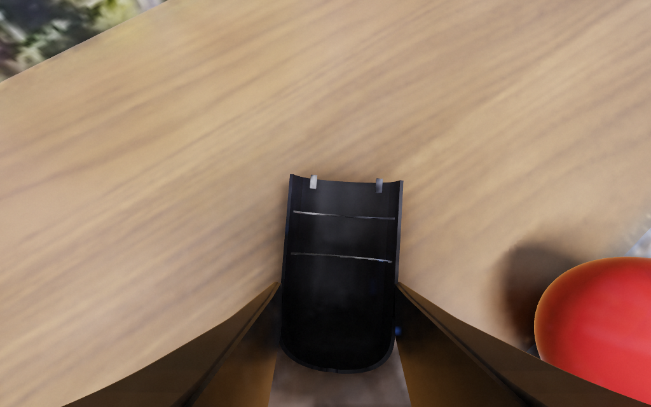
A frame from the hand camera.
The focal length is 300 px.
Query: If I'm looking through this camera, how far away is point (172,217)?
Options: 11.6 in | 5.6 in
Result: 5.6 in
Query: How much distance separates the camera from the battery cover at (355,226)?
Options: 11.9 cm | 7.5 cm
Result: 11.9 cm
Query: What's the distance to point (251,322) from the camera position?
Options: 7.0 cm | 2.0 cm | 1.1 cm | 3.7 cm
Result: 7.0 cm
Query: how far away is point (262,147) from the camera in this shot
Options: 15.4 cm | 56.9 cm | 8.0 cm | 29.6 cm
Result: 15.4 cm
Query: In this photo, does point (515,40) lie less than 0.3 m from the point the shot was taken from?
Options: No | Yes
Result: Yes
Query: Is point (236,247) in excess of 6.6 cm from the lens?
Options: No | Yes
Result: Yes
